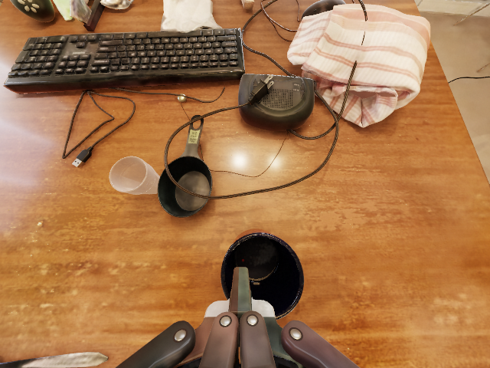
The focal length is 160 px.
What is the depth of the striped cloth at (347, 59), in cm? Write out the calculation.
True size ≈ 21.2 cm
Endpoints: (290, 43), (421, 80)
Apparent size = √((421 − 290)² + (80 − 43)²) = 136 px
Distance = focal length × true size ÷ apparent size = 160 × 21.2 ÷ 136 = 24.9 cm
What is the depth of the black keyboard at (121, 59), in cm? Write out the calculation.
True size ≈ 44.1 cm
Endpoints: (12, 66), (243, 52)
Apparent size = √((243 − 12)² + (66 − 52)²) = 231 px
Distance = focal length × true size ÷ apparent size = 160 × 44.1 ÷ 231 = 30.5 cm
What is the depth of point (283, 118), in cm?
26.6
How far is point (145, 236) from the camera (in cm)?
25.9
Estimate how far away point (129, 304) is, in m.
0.236
